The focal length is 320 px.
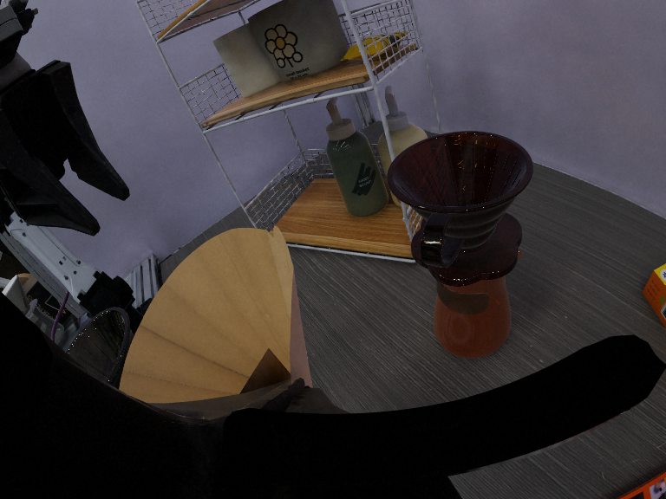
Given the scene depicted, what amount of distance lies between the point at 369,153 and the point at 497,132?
31.7 centimetres

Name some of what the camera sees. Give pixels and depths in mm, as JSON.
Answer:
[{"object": "green soap dispenser", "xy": [357, 162], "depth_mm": 452}, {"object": "dark brown dripper", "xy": [464, 200], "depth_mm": 253}, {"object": "grey printed container", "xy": [306, 48], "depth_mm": 352}, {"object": "white wire rack", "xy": [368, 9], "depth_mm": 252}]

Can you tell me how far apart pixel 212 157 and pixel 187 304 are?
0.681 metres

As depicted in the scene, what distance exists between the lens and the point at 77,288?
380mm

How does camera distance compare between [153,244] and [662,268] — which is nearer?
[662,268]

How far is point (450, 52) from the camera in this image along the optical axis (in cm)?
52.2

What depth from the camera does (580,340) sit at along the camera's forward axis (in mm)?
262

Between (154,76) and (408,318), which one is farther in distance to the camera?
(154,76)

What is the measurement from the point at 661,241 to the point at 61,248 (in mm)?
900

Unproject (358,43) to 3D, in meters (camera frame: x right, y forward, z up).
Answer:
(0.023, 0.245, 0.186)

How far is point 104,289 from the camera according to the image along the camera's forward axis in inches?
16.05

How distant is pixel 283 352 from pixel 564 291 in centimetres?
33.8

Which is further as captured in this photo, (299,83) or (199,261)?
(299,83)

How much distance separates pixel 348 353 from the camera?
14.46 inches

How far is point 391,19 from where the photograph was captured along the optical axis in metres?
0.575

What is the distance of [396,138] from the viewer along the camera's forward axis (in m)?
0.421

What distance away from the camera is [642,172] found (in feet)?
1.065

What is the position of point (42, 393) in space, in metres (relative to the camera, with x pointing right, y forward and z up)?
(-0.032, 0.022, -0.016)
